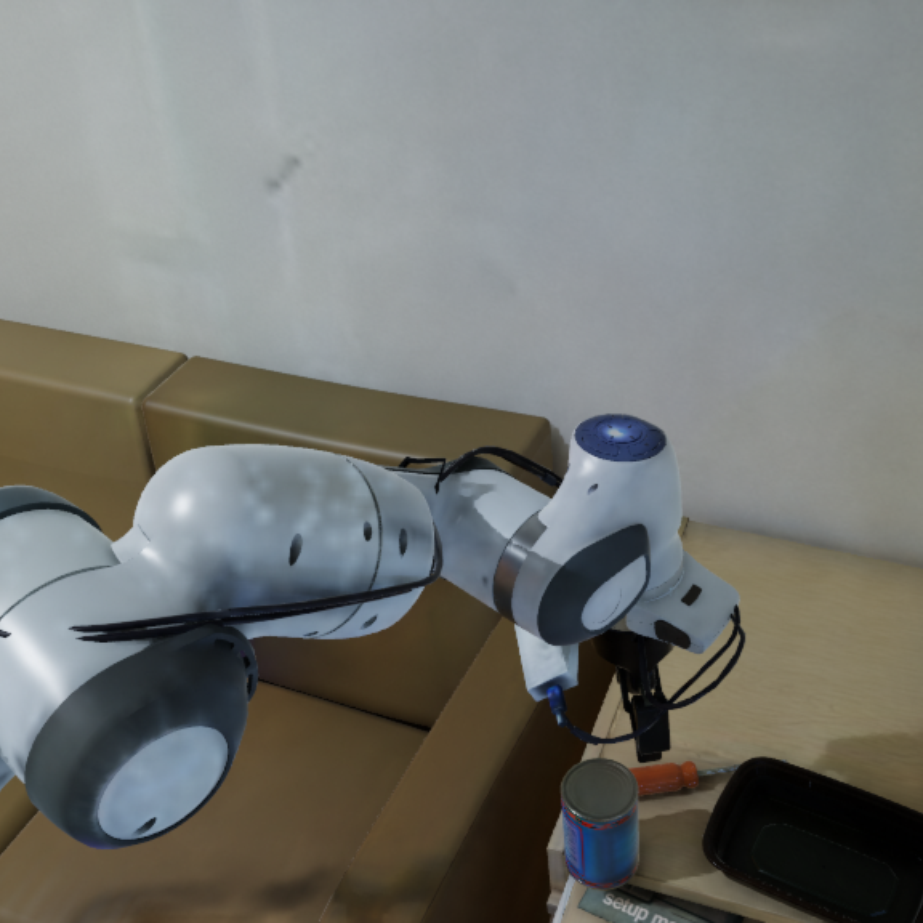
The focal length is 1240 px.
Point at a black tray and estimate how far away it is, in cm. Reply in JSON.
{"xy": [885, 867], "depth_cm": 122.1}
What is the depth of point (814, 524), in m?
1.581
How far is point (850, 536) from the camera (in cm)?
156.9
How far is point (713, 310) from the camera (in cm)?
145.4
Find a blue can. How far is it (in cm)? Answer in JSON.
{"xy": [590, 827], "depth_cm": 117.2}
